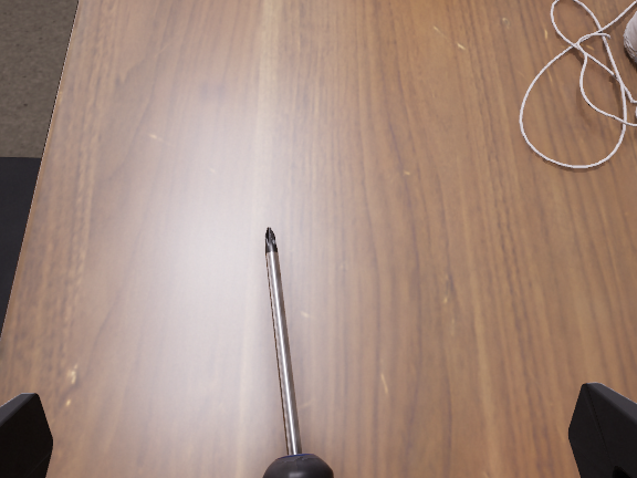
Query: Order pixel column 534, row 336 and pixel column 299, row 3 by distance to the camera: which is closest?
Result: pixel column 534, row 336
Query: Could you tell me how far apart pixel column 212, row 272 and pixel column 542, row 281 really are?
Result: about 15.8 cm
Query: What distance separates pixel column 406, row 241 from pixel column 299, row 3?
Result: about 16.3 cm
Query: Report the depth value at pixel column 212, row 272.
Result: about 27.2 cm
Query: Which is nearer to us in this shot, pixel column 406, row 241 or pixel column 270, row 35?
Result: pixel column 406, row 241
